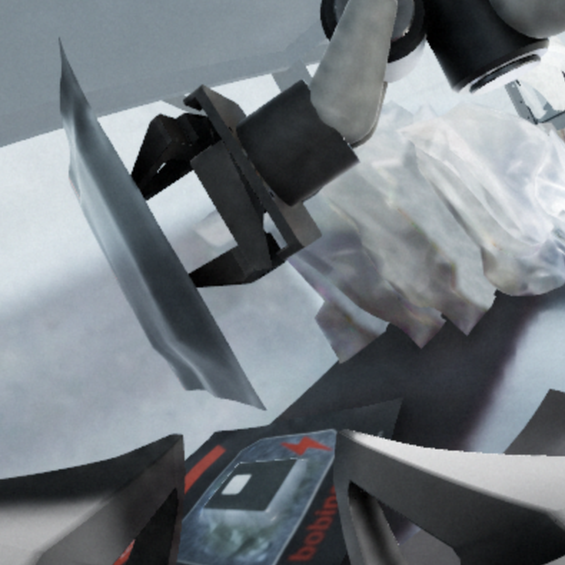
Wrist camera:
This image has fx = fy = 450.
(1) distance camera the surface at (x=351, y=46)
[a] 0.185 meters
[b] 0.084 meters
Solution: a
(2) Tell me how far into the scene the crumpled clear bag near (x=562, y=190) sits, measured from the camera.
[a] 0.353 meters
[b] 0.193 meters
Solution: a
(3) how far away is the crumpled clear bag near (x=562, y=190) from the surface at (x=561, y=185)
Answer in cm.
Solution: 1.5 centimeters
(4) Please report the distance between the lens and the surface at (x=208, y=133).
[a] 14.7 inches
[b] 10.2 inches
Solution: b
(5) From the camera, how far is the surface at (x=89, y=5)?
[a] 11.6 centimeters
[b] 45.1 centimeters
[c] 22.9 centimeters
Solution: c
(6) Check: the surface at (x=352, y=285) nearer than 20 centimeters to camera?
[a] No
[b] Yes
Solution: a
